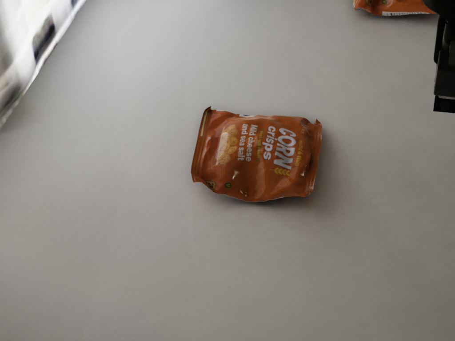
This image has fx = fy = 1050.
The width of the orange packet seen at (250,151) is 0.15 m.
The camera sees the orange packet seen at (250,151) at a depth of 1.23 m.
